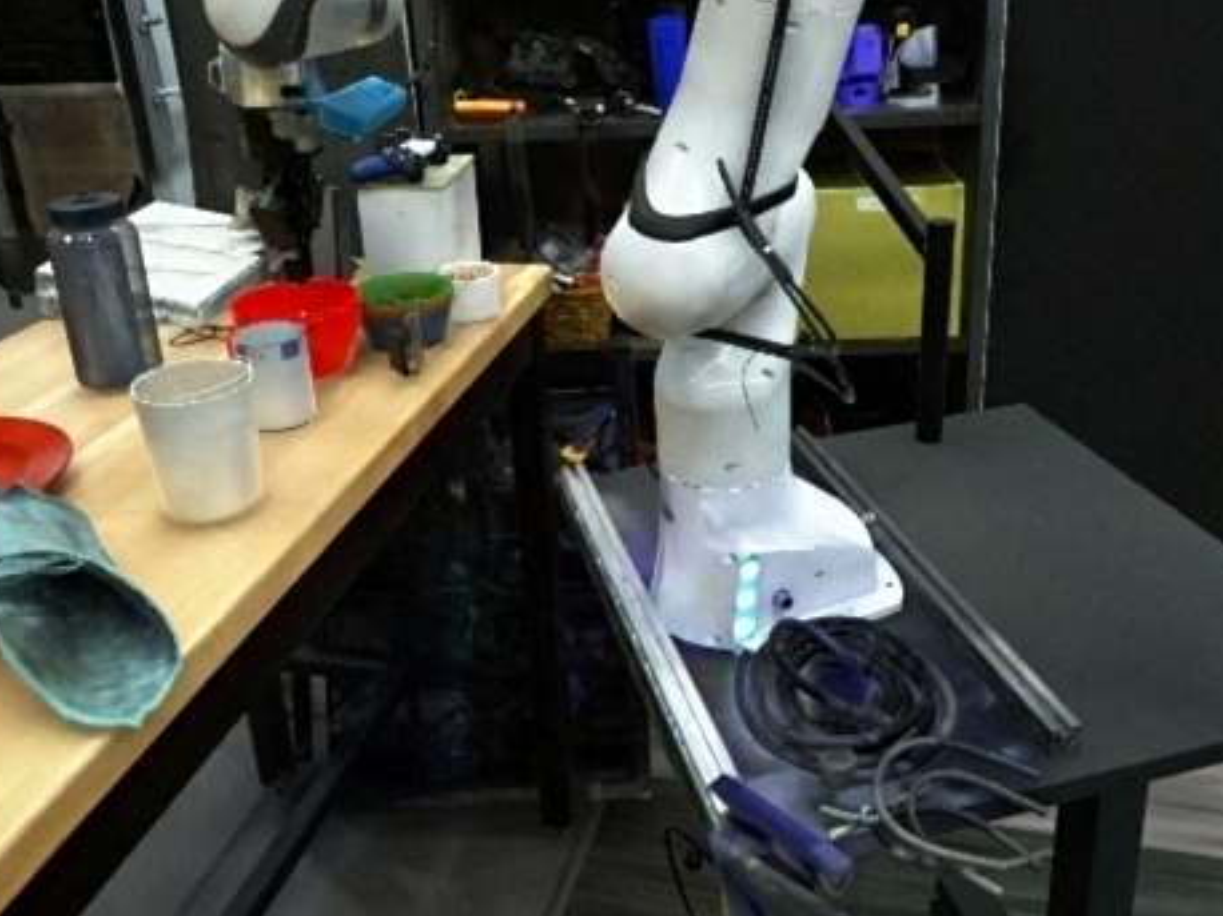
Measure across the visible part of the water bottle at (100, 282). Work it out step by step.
Physical size ≈ 17.8 cm
Edges: (89, 224), (122, 387)
Apparent size = √((122 - 89)² + (387 - 224)²) = 166 px
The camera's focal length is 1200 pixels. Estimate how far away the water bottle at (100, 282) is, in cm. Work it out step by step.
Depth = focal length × physical size / apparent size = 1200 × 17.8 / 166 = 128.7 cm
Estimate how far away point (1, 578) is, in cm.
78.3
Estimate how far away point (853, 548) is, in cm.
101.5
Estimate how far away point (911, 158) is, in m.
2.131
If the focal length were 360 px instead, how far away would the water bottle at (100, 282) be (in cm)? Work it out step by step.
Depth = focal length × physical size / apparent size = 360 × 17.8 / 166 = 38.6 cm
